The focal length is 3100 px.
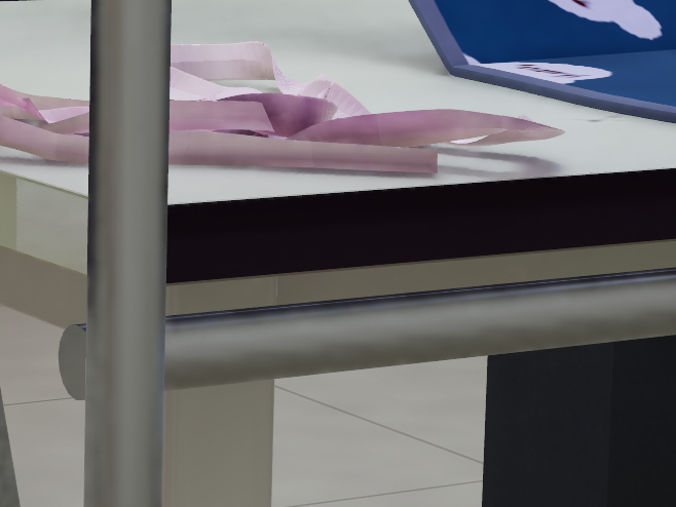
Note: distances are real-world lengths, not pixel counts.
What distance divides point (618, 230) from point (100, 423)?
0.749 feet

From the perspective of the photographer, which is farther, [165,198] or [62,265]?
[62,265]

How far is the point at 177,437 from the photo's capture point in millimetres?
980

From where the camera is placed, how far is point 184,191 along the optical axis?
943 millimetres

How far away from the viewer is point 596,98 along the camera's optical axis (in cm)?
116.6

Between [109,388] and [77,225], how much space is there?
0.588ft

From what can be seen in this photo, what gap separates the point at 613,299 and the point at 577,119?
0.562 ft

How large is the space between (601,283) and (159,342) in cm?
18.0

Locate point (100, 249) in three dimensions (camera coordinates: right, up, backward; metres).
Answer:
(-0.065, 0.001, -0.850)

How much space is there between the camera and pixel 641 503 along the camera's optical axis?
196.8cm

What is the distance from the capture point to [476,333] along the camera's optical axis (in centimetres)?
94.8

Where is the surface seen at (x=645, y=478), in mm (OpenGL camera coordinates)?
(195, -143, -1967)

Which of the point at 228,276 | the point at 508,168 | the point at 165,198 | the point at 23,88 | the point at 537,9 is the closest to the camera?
the point at 165,198

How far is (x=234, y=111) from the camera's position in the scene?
1.009 m

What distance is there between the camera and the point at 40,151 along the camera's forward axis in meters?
0.997

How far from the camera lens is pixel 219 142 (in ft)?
3.259

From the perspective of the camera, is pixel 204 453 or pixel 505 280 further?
pixel 505 280
